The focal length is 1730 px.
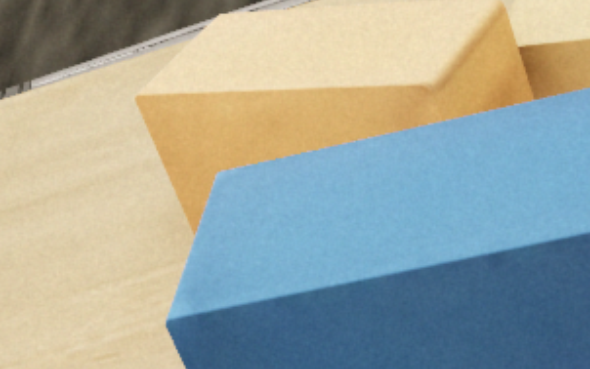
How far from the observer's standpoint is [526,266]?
0.21 metres

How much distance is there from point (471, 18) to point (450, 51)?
0.01 meters

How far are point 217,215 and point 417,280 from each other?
3.9cm

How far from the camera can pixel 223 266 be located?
0.23 metres

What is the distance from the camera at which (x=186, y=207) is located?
1.307 ft

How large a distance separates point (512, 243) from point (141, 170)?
24.0cm

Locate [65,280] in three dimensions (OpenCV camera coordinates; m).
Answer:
(-0.053, 0.022, 0.407)

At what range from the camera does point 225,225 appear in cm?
24.1

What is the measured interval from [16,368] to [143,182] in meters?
0.07

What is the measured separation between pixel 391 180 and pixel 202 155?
0.502ft

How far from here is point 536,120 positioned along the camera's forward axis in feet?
0.78

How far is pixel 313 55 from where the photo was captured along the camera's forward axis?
1.220 feet

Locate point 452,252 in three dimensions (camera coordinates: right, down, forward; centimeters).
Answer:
(2.0, 0.9, 21.6)

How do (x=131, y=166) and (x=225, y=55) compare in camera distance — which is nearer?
(x=225, y=55)

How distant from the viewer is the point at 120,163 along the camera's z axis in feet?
1.48

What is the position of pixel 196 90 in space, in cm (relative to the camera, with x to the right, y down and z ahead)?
(-2.1, -2.0, 37.6)

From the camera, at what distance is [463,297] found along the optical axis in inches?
8.55

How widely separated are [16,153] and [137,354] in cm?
12.5

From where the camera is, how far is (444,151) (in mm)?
239
